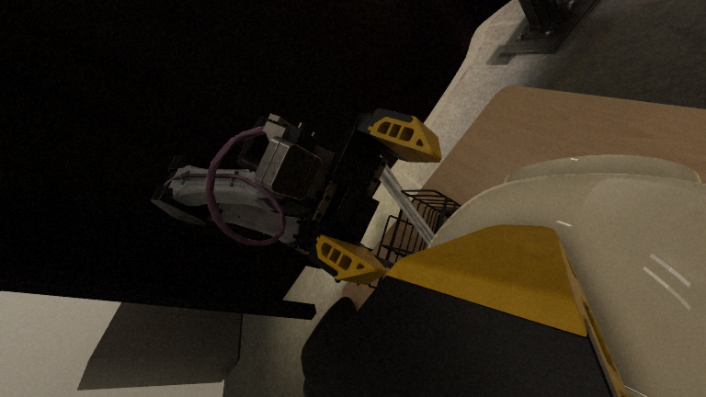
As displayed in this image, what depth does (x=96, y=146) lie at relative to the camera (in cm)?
81.6

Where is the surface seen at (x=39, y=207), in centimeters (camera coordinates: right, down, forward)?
(-138.8, 3.9, 102.8)

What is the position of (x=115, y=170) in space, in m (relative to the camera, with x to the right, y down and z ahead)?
(-0.874, -0.103, 0.855)

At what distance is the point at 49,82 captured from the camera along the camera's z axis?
70.5 cm

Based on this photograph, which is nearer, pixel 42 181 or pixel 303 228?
pixel 303 228

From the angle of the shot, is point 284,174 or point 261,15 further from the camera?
point 261,15

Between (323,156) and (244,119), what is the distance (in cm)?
86.1

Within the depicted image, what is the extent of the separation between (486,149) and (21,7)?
48.86 inches

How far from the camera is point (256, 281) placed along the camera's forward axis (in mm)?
1632

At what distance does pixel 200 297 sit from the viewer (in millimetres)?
1336

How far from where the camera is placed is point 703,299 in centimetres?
4.3

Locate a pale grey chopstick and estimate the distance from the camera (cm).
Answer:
[381,177], 36.9 cm

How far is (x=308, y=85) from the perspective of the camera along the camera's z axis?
97.9cm

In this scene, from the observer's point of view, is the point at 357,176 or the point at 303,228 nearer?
the point at 357,176

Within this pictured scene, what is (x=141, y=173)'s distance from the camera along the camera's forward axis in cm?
88.8

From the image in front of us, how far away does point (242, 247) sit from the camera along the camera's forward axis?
126.7 centimetres

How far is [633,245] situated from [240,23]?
1075 millimetres

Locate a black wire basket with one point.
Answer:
[442,214]

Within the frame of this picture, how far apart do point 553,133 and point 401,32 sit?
93.9 centimetres
